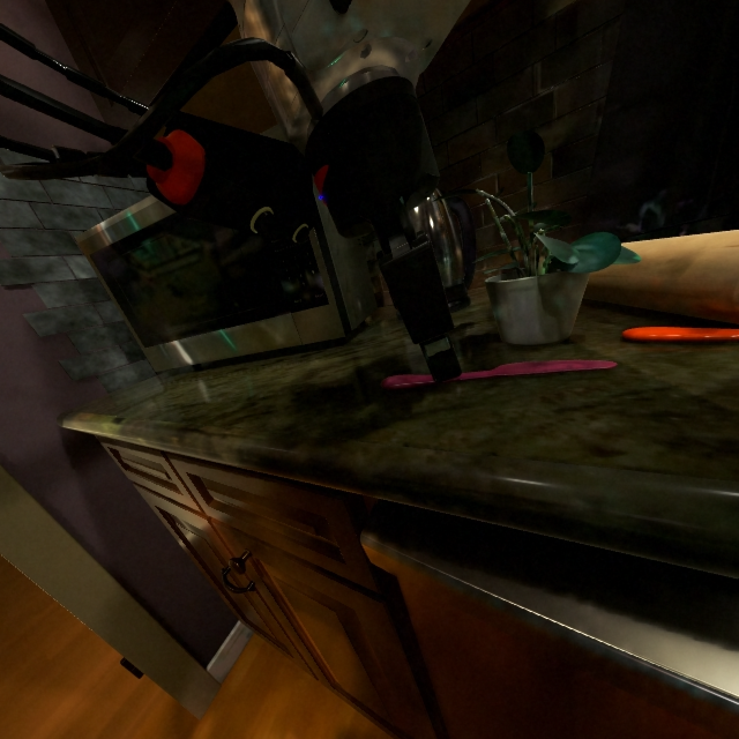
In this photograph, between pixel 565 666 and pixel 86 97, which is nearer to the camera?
pixel 565 666

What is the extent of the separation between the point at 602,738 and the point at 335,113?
42.7 cm

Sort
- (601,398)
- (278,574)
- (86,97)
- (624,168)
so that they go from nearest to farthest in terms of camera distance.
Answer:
1. (601,398)
2. (278,574)
3. (624,168)
4. (86,97)

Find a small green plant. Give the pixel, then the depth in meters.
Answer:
(543, 313), 0.206 meters

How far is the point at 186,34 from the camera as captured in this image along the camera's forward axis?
1.283 ft

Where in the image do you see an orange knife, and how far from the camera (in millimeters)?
(682, 333), 172 millimeters

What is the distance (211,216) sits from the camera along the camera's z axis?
0.125 m

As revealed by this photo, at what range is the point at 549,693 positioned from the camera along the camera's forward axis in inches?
6.70

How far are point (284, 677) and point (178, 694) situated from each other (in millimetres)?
269

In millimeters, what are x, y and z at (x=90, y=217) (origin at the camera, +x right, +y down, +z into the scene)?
(-623, -339, 537)

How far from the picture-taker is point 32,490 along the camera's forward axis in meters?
0.459

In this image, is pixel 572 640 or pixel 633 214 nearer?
pixel 572 640

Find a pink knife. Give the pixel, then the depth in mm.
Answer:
(530, 367), 187 mm

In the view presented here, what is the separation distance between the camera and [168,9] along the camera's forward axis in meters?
0.397

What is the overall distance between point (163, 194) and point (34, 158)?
0.751 m

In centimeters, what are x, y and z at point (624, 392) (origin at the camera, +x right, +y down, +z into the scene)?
(15.0, 1.3, 14.1)

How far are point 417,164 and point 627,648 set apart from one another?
0.763 feet

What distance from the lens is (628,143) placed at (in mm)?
421

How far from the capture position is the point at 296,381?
30.4 centimetres

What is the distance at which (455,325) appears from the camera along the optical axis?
366 millimetres
